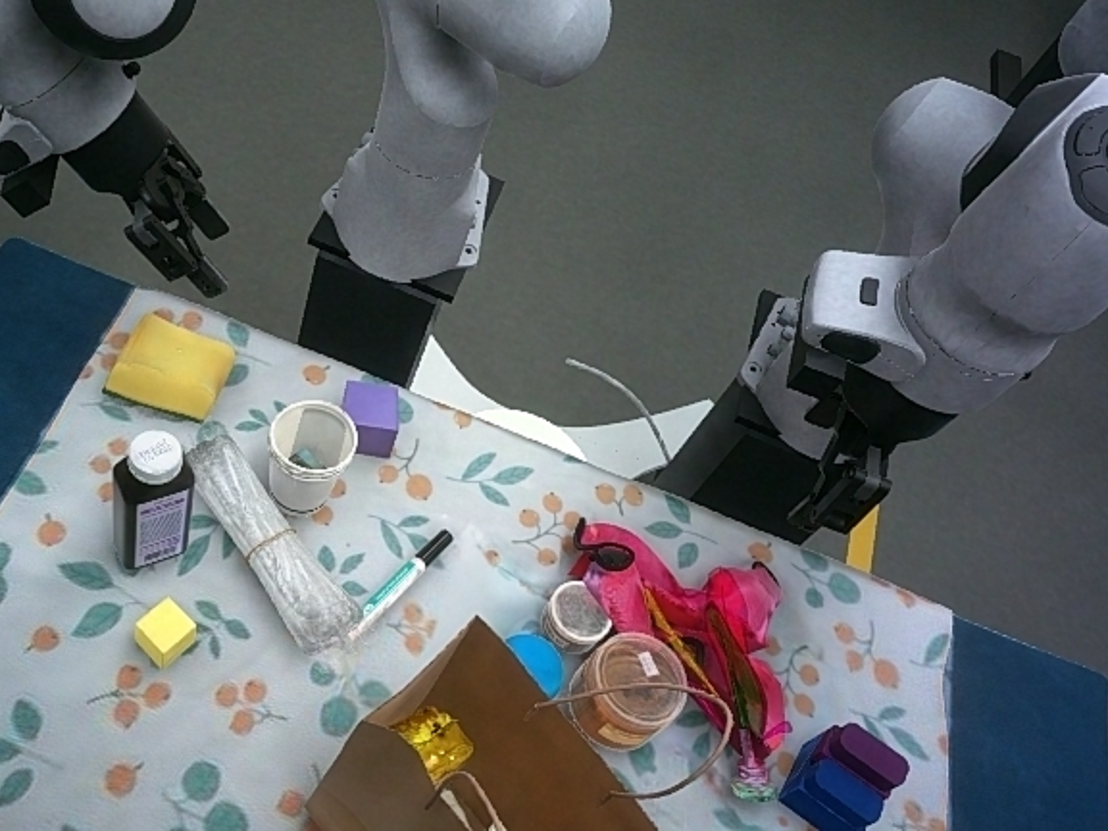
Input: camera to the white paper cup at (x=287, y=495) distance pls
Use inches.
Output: 38.9
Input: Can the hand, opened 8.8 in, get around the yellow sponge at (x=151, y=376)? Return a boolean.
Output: True
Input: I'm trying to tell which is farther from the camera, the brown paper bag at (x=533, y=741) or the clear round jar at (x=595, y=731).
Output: clear round jar
